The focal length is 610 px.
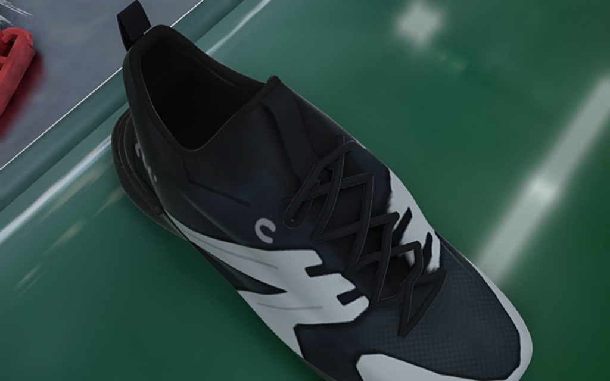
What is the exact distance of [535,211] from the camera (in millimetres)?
317

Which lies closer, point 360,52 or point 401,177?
point 401,177

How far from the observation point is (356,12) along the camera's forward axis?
38.0cm

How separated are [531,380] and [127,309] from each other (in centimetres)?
19.0

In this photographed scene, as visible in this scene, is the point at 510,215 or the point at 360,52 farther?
the point at 360,52

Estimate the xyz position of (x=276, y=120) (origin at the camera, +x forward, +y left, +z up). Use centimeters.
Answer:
(20.4, 0.9, 2.3)

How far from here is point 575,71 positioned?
0.362 meters

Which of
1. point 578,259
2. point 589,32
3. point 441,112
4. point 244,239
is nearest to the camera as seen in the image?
point 244,239

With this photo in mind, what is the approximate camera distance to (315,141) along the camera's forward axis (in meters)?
0.218

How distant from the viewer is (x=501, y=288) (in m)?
0.297

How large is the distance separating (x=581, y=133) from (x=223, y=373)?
0.233 meters

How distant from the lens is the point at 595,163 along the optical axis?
0.332 meters

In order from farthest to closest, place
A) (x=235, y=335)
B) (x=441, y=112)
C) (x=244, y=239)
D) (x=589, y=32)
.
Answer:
(x=589, y=32) → (x=441, y=112) → (x=235, y=335) → (x=244, y=239)

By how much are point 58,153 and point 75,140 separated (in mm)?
11

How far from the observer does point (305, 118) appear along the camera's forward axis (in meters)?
0.216

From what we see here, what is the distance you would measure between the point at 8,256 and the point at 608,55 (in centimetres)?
35.6

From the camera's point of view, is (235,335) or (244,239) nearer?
(244,239)

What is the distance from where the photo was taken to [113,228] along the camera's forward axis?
12.10 inches

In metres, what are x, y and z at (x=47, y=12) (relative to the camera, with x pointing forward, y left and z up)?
(0.341, 0.144, 0.100)

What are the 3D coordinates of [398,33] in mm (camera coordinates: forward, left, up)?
(373, -57, 96)

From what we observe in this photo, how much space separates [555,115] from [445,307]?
16.1 cm

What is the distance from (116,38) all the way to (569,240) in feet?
0.863

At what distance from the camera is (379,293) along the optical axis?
0.233 meters
